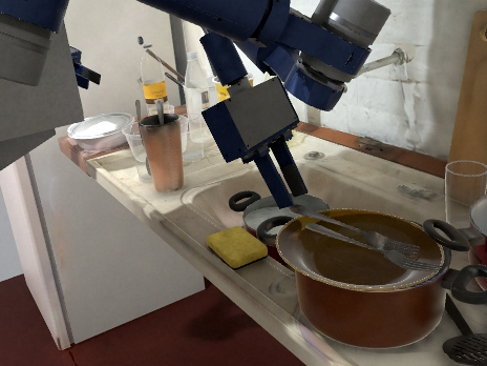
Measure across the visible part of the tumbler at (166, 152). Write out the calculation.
True size ≈ 8.2 cm
Endpoints: (145, 154), (182, 152)
Size in pixels = √((182 - 145)² + (154 - 152)²) = 37 px
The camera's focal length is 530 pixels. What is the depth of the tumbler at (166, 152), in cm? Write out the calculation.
Depth = focal length × true size / size in pixels = 530 × 8.2 / 37 = 117.5 cm
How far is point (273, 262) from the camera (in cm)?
90.3
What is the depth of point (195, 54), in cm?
145.7
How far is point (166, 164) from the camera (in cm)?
118.5
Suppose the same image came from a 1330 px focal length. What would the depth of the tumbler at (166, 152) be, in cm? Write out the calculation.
Depth = focal length × true size / size in pixels = 1330 × 8.2 / 37 = 294.8 cm
